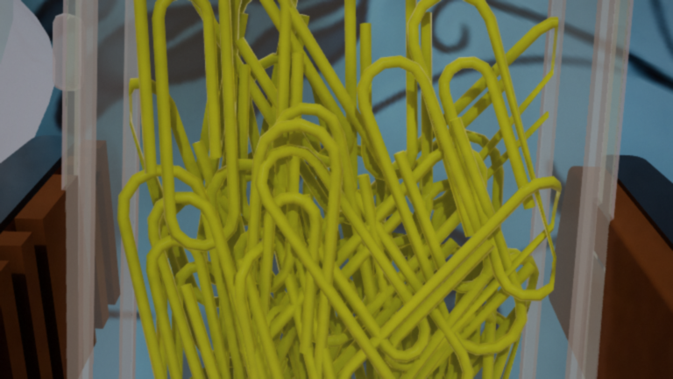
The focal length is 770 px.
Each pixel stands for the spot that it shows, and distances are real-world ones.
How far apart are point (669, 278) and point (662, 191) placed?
0.047 feet

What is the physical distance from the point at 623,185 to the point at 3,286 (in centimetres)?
4.8

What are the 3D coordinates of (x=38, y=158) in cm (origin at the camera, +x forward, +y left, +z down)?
(6.6, 2.5, -0.3)

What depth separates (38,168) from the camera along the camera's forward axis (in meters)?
0.064

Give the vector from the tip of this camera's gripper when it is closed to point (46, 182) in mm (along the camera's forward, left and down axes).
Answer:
(-13, 23, -4)

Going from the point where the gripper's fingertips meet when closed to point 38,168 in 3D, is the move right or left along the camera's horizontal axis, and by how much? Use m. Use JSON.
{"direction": "left", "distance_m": 0.025}

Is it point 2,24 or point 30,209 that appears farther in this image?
point 2,24

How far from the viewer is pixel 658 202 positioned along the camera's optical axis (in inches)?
2.44

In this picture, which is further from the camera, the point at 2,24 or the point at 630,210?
the point at 2,24

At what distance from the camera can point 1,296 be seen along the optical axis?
0.158 ft

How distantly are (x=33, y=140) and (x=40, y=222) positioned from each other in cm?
1.8

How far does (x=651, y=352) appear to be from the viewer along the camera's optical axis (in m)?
0.051

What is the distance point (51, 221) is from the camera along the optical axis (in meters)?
0.056

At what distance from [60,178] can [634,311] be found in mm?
44

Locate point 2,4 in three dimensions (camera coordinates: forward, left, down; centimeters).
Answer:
(8.1, 3.5, -1.9)

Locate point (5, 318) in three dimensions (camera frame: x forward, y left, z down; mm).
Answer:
(49, 21, 8)

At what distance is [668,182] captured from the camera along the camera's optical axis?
0.066 metres

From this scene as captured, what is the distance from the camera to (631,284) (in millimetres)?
55

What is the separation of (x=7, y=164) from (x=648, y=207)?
5.2 cm

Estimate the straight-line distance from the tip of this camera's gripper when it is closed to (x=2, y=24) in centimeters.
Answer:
4.2

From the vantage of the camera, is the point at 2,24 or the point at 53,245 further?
the point at 2,24

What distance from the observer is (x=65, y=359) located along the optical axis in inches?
2.38

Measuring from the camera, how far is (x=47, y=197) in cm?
5.8
